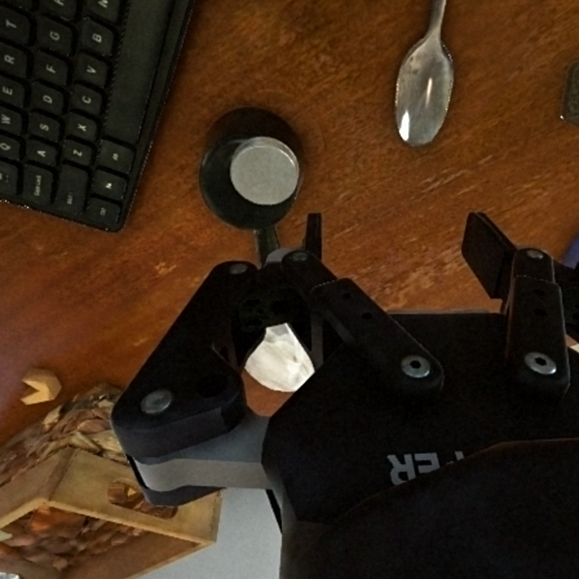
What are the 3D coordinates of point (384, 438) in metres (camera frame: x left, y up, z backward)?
(-0.018, -0.026, -0.067)

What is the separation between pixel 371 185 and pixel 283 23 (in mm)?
129

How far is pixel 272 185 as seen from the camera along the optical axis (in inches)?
9.54

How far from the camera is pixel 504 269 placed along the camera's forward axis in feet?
0.40

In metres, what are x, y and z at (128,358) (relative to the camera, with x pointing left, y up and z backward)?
(0.161, -0.069, -0.444)

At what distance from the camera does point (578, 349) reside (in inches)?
62.70

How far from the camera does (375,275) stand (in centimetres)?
35.5

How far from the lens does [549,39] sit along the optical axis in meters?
0.21

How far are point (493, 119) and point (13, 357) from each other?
0.51 meters

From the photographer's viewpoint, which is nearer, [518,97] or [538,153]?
[518,97]

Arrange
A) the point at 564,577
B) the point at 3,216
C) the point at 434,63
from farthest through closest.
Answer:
the point at 3,216, the point at 434,63, the point at 564,577

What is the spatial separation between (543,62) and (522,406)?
10.72 inches

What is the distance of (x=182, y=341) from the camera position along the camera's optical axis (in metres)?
0.09

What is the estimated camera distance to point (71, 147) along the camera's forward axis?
10.39 inches

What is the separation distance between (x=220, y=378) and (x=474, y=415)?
2.03 inches

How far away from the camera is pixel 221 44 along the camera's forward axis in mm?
232

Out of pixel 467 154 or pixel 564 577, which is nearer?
pixel 564 577
